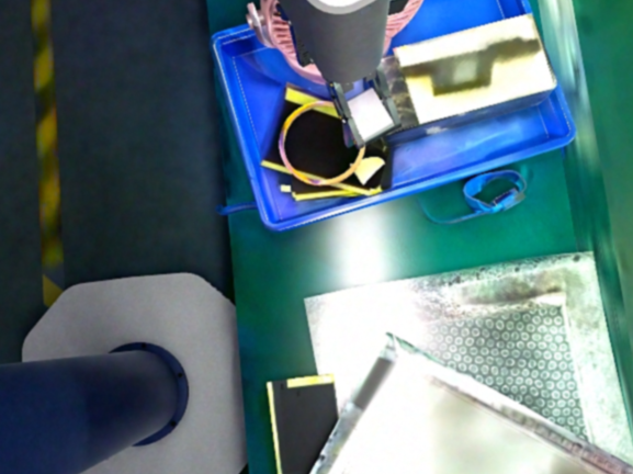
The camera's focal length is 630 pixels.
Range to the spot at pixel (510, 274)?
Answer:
62.6 centimetres
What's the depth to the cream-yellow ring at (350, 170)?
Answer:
61.8 centimetres
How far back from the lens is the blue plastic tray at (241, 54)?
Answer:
65.7 centimetres
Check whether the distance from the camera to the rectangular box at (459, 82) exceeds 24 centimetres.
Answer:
Yes
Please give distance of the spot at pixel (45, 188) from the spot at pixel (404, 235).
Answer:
107.9 centimetres
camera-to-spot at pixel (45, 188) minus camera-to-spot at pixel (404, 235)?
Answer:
80.9 centimetres
